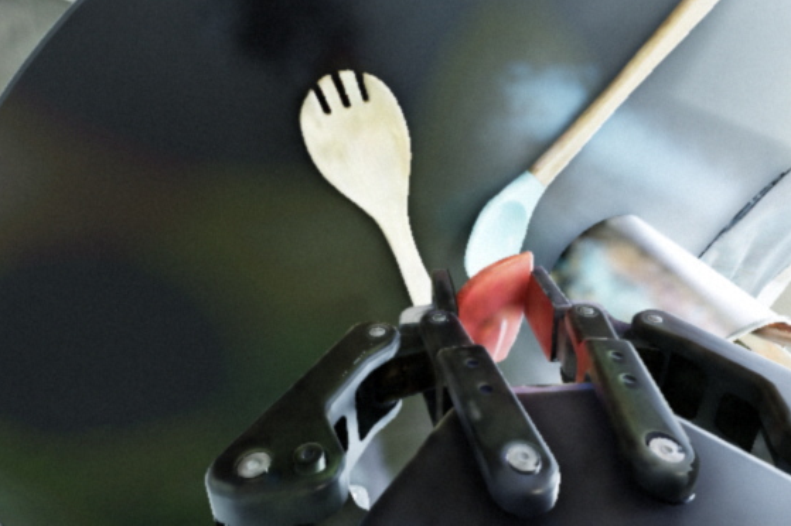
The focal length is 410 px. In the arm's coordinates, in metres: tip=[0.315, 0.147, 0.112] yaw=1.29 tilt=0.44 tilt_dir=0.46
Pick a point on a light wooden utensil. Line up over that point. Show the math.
Light wooden utensil: at (374, 149)
Where the gripper would land: (390, 149)
Offset right in the image ≈ -0.010 m
Offset up in the image ≈ 0.000 m
Image right, in the arm's axes = (cos(yaw), sin(yaw)) = (cos(1.29), sin(1.29)) = (0.277, 0.961)
Image up, in the arm's axes = (-sin(yaw), cos(yaw)) = (-0.961, 0.277)
Move = offset right * image right + offset up * image up = -0.010 * (0.277, 0.961) + 0.000 * (-0.961, 0.277) = (-0.003, -0.010) m
New position = tip + move = (0.315, 0.147) + (-0.003, -0.010) = (0.312, 0.137) m
Distance to move = sqrt((-0.003)^2 + (-0.010)^2) = 0.010 m
Lined up to begin with (within 0.02 m)? 0.010 < 0.02, so yes
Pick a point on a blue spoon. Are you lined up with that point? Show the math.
Blue spoon: at (490, 242)
Where the gripper would land: (390, 149)
Offset right in the image ≈ 0.080 m
Offset up in the image ≈ -0.093 m
Image right, in the arm's axes = (cos(yaw), sin(yaw)) = (cos(1.29), sin(1.29)) = (0.277, 0.961)
Image up, in the arm's axes = (-sin(yaw), cos(yaw)) = (-0.961, 0.277)
Move = offset right * image right + offset up * image up = 0.080 * (0.277, 0.961) + (-0.093) * (-0.961, 0.277) = (0.112, 0.051) m
New position = tip + move = (0.315, 0.147) + (0.112, 0.051) = (0.427, 0.198) m
Distance to move = sqrt(0.112^2 + 0.051^2) = 0.123 m
Lined up (within 0.02 m)? 0.123 >= 0.02, so no
